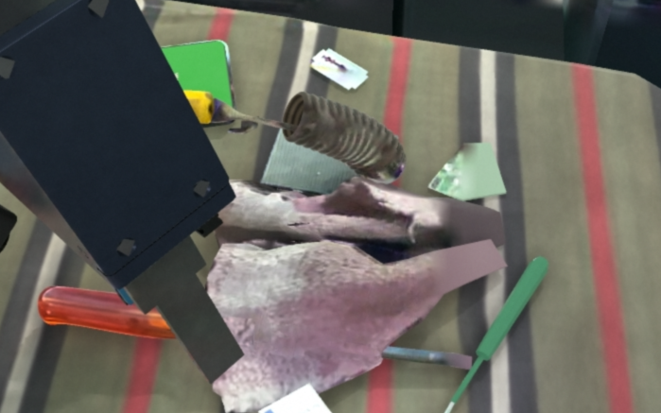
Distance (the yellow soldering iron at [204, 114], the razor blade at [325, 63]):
16.2 cm
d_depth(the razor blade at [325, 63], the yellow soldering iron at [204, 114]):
13.8 cm
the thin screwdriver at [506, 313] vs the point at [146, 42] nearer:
the point at [146, 42]
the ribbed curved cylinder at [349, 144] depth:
54.7 cm
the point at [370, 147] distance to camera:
55.1 cm
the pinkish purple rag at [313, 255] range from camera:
53.3 cm
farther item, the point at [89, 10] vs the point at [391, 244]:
the point at [391, 244]
